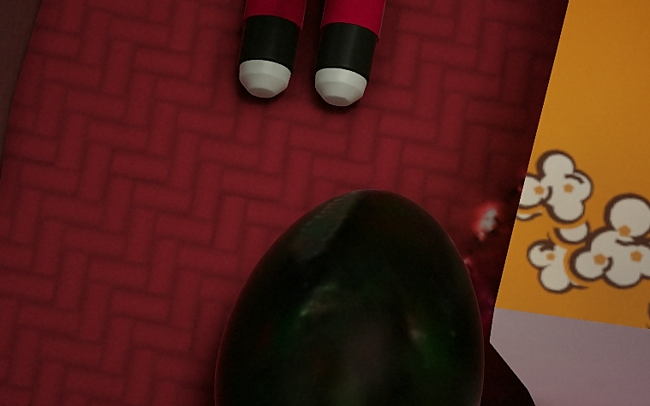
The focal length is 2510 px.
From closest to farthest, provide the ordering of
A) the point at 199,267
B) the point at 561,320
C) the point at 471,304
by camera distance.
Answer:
the point at 561,320
the point at 471,304
the point at 199,267

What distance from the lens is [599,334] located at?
1.909 feet

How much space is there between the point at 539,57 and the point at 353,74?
54 millimetres

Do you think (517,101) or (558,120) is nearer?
(558,120)

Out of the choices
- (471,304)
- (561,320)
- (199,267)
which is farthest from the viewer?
(199,267)

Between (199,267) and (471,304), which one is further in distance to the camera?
(199,267)

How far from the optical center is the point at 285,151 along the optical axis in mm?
683

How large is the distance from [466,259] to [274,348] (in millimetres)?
90

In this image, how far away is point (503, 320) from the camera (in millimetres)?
583

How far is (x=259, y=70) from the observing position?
2.216 ft

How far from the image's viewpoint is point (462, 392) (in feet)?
1.995

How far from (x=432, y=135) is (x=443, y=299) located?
0.283 feet

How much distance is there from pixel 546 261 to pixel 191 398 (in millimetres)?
123

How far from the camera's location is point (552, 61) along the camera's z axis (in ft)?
2.267

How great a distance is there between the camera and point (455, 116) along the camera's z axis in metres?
0.686

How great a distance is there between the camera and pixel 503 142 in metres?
0.683

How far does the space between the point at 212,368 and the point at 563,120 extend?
0.124 metres

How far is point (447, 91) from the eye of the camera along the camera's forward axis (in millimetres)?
688

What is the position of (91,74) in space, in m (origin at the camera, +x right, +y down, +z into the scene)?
(-0.064, -0.035, 0.691)

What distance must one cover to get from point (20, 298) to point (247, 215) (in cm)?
6.5

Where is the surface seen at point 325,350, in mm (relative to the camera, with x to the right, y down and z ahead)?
(0, 35, 595)

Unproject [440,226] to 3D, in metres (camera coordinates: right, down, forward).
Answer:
(0.029, 0.006, 0.629)

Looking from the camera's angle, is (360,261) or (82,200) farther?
(82,200)
